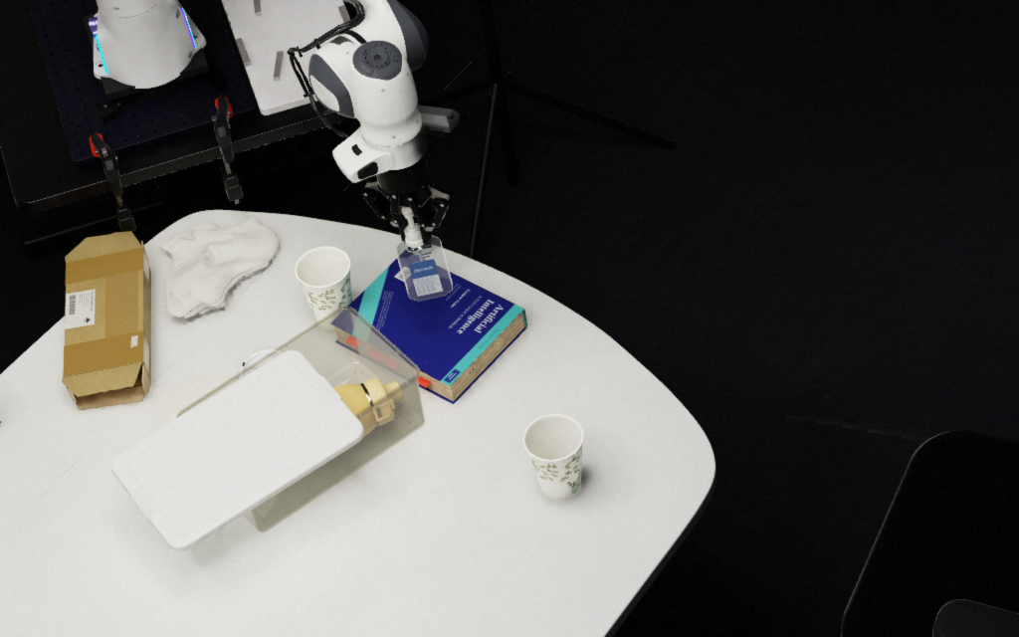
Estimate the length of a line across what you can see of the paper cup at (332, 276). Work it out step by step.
Real span ≈ 8.1 cm
Edge pixels: (303, 290), (350, 268)
Span in pixels = √((350 − 303)² + (290 − 268)²) = 52 px
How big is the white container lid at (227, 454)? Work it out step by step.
Real span ≈ 33.4 cm
Edge pixels: (139, 510), (333, 388)
Span in pixels = √((333 − 139)² + (510 − 388)²) = 229 px
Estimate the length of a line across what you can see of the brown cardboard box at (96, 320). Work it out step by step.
Real span ≈ 13.3 cm
Edge pixels: (64, 320), (151, 320)
Span in pixels = 151 − 64 = 87 px
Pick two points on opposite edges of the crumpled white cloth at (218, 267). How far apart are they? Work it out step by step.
Real span ≈ 16.2 cm
Edge pixels: (168, 274), (269, 261)
Span in pixels = √((269 − 168)² + (274 − 261)²) = 102 px
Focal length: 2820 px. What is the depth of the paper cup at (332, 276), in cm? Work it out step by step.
Distance from the camera = focal length × real span ÷ span in pixels = 2820 × 8.1 ÷ 52 = 439.3 cm
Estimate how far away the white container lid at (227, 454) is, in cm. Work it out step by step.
Distance from the camera = focal length × real span ÷ span in pixels = 2820 × 33.4 ÷ 229 = 411.3 cm
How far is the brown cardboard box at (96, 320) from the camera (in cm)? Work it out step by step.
Distance from the camera = focal length × real span ÷ span in pixels = 2820 × 13.3 ÷ 87 = 431.1 cm
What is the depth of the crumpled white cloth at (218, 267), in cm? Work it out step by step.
Distance from the camera = focal length × real span ÷ span in pixels = 2820 × 16.2 ÷ 102 = 447.9 cm
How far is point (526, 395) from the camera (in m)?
4.240
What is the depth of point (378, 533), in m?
4.095
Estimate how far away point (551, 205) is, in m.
5.508
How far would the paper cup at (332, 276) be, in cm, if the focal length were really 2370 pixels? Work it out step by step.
Distance from the camera = focal length × real span ÷ span in pixels = 2370 × 8.1 ÷ 52 = 369.2 cm
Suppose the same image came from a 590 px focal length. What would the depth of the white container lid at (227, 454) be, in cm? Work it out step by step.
Distance from the camera = focal length × real span ÷ span in pixels = 590 × 33.4 ÷ 229 = 86.1 cm
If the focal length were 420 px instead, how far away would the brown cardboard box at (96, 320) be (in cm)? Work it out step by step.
Distance from the camera = focal length × real span ÷ span in pixels = 420 × 13.3 ÷ 87 = 64.2 cm
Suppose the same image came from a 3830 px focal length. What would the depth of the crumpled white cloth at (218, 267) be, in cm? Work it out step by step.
Distance from the camera = focal length × real span ÷ span in pixels = 3830 × 16.2 ÷ 102 = 608.3 cm
